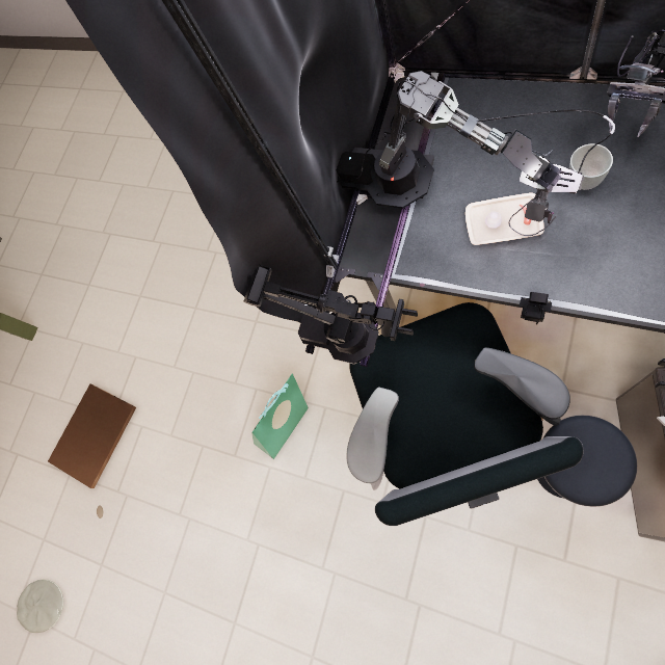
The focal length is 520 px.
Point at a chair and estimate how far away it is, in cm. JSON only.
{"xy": [483, 439], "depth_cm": 158.3}
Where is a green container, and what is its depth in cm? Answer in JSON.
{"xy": [294, 403], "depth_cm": 217.1}
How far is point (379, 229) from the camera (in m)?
1.65
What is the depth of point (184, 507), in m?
2.33
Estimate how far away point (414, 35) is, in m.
1.66
